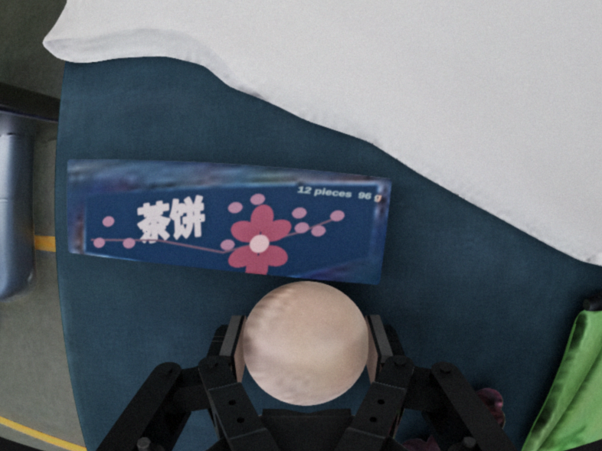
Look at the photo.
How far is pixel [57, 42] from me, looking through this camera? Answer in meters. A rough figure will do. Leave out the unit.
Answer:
0.18
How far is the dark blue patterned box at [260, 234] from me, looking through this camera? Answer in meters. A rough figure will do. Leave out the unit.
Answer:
0.17
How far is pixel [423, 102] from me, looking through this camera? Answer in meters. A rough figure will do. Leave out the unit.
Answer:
0.19
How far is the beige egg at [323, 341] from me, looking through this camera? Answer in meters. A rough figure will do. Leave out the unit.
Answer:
0.16
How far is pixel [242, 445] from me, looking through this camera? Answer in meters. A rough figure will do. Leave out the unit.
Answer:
0.09
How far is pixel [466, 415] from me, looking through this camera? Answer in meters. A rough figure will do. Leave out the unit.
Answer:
0.11
